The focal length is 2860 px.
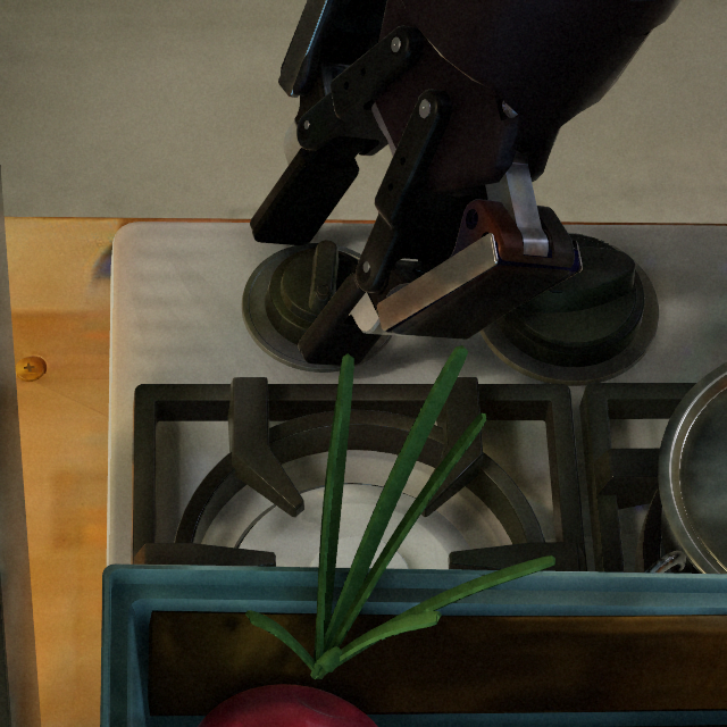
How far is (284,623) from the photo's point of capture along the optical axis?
0.69m

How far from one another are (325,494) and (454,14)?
195mm

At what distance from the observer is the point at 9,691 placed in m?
0.62

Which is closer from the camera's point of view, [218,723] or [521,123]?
[218,723]

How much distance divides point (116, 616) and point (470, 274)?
0.18 metres

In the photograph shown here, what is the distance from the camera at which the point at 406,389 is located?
894 millimetres

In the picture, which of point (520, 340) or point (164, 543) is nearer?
point (164, 543)

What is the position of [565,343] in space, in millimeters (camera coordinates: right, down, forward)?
(64, -6, 907)

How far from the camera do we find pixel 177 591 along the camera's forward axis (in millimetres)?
687

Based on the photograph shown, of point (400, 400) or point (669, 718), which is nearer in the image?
point (669, 718)

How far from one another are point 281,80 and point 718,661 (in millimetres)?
285

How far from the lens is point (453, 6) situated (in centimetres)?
79.5

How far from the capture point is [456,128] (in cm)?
82.9

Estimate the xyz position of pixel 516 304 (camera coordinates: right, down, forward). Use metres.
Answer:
(0.045, -0.017, 0.839)

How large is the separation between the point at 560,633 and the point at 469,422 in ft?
0.63

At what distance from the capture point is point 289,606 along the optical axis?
0.69 meters

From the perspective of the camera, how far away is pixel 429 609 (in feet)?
2.16

